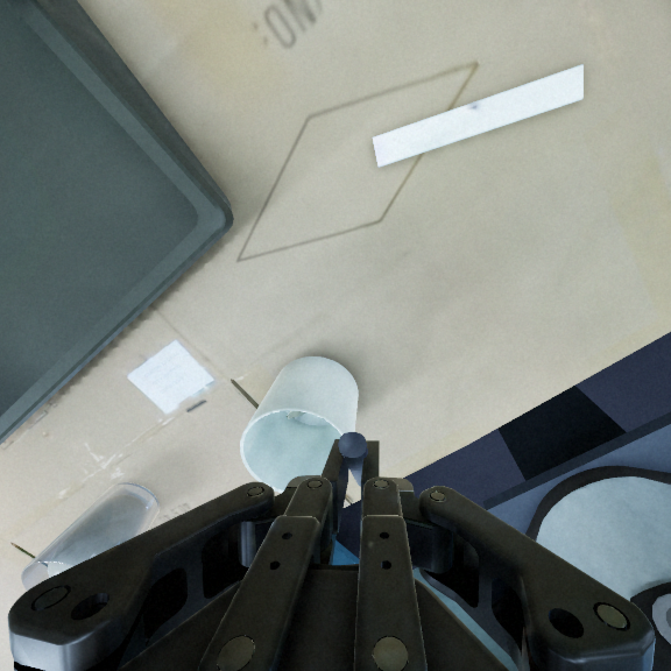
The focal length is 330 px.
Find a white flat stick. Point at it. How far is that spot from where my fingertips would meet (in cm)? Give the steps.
Where the fingertips would meet: pixel (357, 461), depth: about 15.6 cm
White flat stick: pixel (401, 148), depth: about 24.0 cm
Forward = object depth - fingertip depth = 24.0 - 15.6 = 8.4 cm
Right of the fingertips: about 2.8 cm
Down from the fingertips: about -19.8 cm
Distance = sqrt(forward^2 + right^2 + down^2) = sqrt(8.4^2 + 2.8^2 + (-19.8)^2) = 21.7 cm
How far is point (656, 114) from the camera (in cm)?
23.4
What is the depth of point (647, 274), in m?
0.276
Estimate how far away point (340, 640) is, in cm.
6.2
